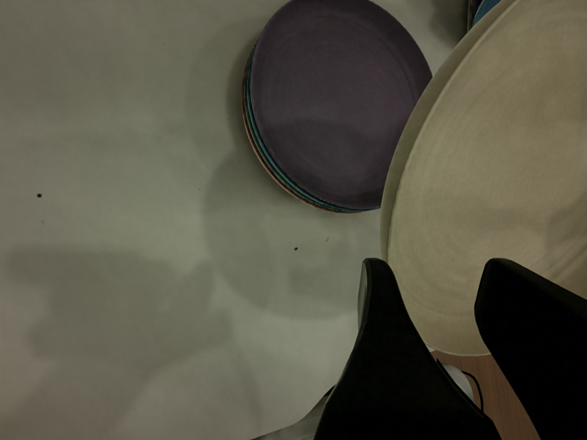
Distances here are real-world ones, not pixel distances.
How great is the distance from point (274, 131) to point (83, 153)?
155 mm

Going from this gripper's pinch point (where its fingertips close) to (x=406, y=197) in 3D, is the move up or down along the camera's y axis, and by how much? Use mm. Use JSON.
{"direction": "up", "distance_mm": 29}

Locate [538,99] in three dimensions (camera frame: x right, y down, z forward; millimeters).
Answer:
(116, -57, 187)

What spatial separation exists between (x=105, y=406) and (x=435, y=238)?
0.275 meters

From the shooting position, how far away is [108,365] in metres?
0.309

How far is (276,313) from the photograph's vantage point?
1.202ft

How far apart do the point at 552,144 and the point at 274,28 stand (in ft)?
0.793

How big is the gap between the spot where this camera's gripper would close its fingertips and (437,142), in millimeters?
80

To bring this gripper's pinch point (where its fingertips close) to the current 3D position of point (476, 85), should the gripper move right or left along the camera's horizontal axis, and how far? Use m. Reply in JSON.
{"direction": "right", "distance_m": 0.037}

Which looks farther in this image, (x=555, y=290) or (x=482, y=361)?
(x=482, y=361)

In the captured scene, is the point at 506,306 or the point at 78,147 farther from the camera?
the point at 78,147

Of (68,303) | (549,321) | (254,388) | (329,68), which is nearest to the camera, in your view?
(549,321)

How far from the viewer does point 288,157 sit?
35.2 cm

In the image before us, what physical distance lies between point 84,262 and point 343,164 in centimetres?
23.7

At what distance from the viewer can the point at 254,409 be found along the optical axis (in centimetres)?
35.1

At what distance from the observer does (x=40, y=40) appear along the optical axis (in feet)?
1.017

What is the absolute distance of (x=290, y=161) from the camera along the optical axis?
13.87 inches

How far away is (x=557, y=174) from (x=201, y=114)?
0.275 metres

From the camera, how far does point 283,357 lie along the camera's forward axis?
36.5 centimetres

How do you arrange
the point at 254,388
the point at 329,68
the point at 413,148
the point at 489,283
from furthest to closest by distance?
the point at 329,68 > the point at 254,388 > the point at 413,148 > the point at 489,283

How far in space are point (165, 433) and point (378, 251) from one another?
0.844 feet

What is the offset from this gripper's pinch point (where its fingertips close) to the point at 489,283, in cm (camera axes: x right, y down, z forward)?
(1.5, -0.1, -0.7)

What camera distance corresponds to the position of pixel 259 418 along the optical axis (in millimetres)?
352

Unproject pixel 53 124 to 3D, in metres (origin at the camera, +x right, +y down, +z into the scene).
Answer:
(-0.187, -0.074, 0.308)

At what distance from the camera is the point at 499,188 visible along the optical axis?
0.205 metres

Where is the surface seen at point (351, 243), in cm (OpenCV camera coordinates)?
(5.9, 2.4, 40.5)
